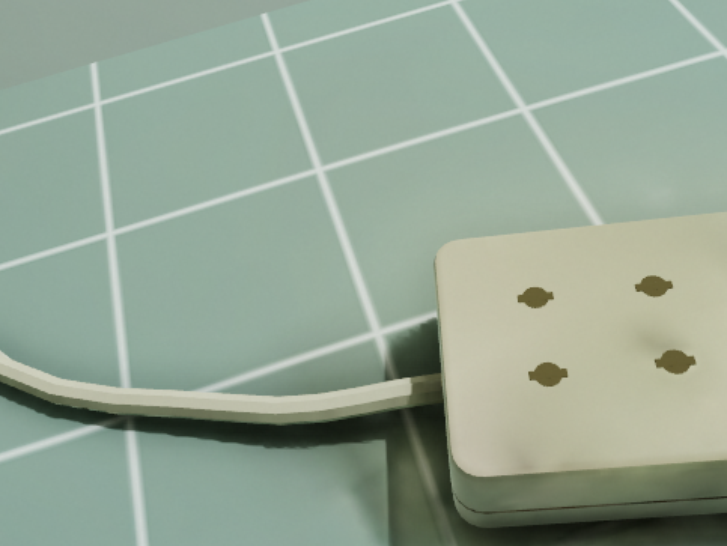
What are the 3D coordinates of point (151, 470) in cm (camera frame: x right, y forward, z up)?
(-4.6, 16.8, -4.2)

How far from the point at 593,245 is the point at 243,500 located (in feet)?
0.288

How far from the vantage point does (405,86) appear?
231 mm

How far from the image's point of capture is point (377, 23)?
0.252 m

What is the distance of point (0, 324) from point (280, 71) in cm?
11.1

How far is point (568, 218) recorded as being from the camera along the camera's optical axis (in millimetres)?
192

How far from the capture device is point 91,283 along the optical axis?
20.3 cm

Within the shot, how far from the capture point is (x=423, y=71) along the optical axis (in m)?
0.234

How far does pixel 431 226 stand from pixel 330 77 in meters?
0.069

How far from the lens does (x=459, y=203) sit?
0.656ft

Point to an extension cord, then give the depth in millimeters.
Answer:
(57, 388), 176 millimeters

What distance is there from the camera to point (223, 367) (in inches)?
7.12

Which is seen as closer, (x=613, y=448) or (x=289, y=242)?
(x=613, y=448)

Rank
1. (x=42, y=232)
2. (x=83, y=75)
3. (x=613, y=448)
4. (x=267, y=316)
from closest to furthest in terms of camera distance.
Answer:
(x=613, y=448) < (x=267, y=316) < (x=42, y=232) < (x=83, y=75)

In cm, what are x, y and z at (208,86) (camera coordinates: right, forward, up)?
(-4.9, 24.5, 5.9)

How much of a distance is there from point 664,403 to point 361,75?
0.468 ft

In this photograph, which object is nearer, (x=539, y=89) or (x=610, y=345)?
(x=610, y=345)

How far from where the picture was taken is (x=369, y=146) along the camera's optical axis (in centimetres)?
21.8
